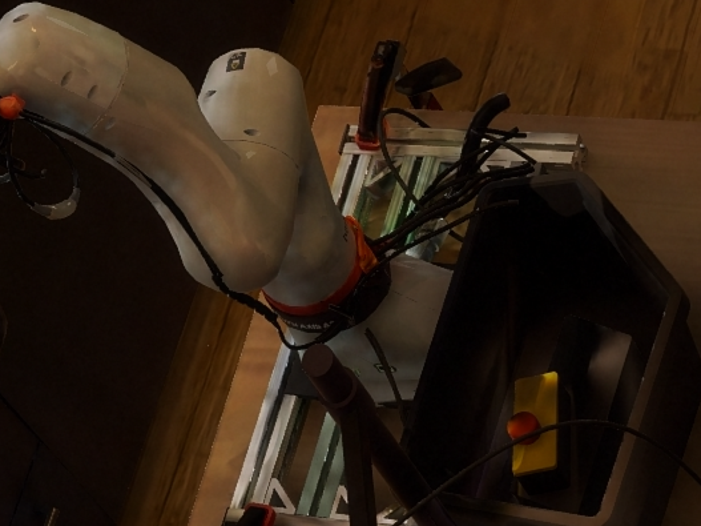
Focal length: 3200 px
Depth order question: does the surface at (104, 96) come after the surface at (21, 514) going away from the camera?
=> no
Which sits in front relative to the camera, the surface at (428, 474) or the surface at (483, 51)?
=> the surface at (428, 474)
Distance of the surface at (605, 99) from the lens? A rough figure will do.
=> 4.4 m
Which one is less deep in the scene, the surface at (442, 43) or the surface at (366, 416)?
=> the surface at (366, 416)
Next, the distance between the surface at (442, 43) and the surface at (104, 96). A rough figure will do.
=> 1.6 m
